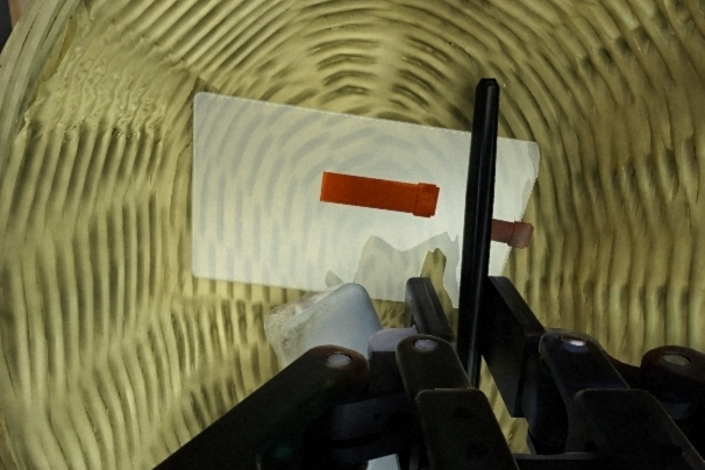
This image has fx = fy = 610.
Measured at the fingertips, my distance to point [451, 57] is 3 inches.
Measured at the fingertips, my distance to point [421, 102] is 2 inches.
